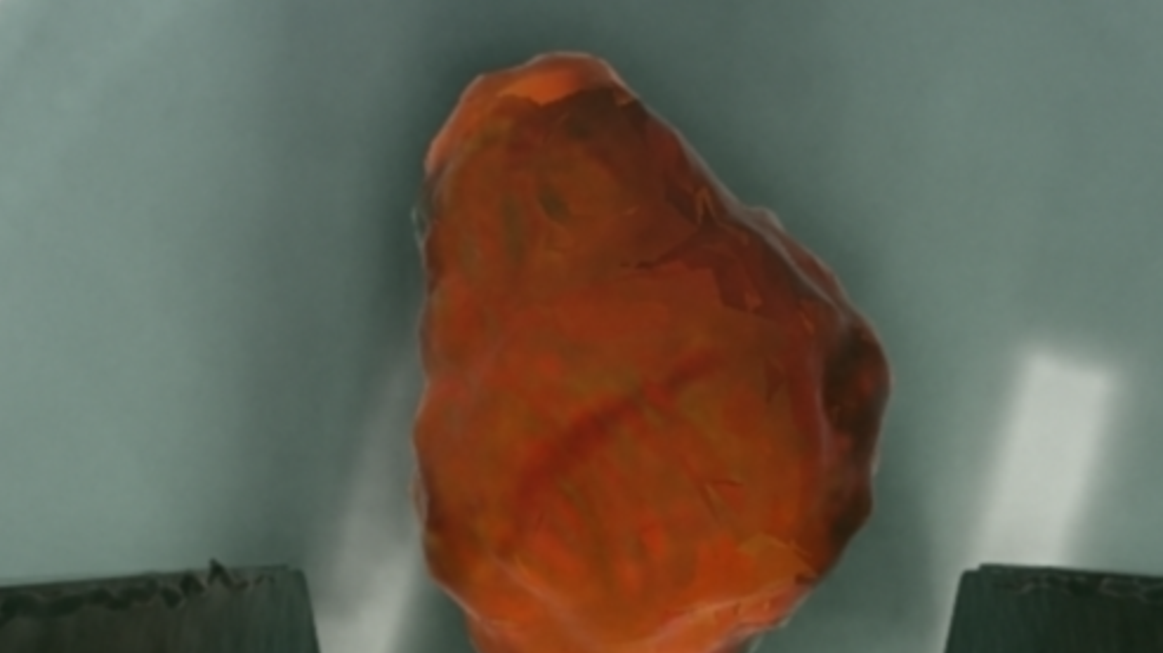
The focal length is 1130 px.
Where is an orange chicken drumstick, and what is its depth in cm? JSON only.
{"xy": [609, 550], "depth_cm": 7.0}
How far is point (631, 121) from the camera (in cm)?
8.0
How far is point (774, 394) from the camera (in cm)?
7.1
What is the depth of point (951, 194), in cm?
10.2
